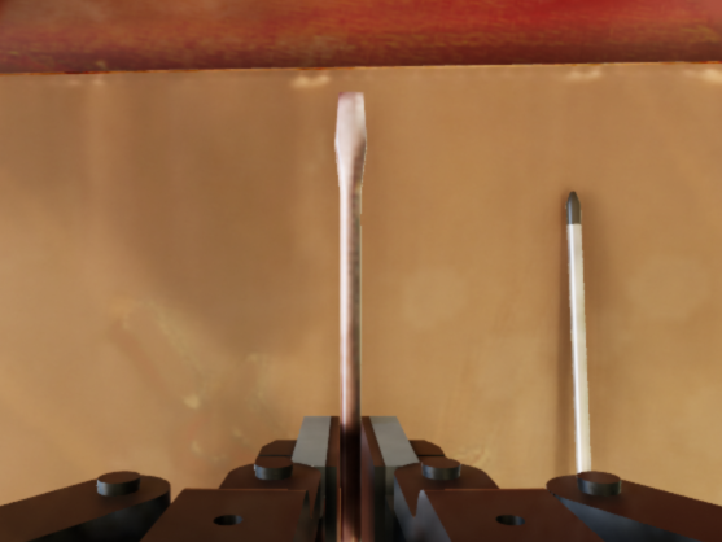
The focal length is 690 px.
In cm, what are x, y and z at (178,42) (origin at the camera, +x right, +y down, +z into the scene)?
(-4.9, -6.2, 18.4)

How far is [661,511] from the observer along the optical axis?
76 mm

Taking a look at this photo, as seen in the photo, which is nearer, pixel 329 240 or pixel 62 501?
pixel 62 501

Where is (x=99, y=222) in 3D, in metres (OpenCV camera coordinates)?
(-0.063, -0.012, 0.164)

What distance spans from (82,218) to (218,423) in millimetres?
59

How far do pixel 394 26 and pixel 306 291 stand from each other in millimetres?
77

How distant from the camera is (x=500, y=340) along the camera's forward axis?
0.168 metres

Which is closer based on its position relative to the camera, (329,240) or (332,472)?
(332,472)

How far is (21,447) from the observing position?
164mm

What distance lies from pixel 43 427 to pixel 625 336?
142 mm

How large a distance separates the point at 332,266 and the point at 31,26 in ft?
0.345

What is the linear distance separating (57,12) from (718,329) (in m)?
0.188

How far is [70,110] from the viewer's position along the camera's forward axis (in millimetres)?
163

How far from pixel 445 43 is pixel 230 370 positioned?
103mm

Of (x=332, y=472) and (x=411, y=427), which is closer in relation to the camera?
(x=332, y=472)

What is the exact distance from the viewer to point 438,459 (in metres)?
0.091

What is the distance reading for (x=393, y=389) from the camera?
0.167 m

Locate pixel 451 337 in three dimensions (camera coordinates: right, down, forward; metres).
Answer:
(0.022, 0.016, 0.168)

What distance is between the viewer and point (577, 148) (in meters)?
0.169

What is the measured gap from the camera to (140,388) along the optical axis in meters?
0.165

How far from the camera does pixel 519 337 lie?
0.169m
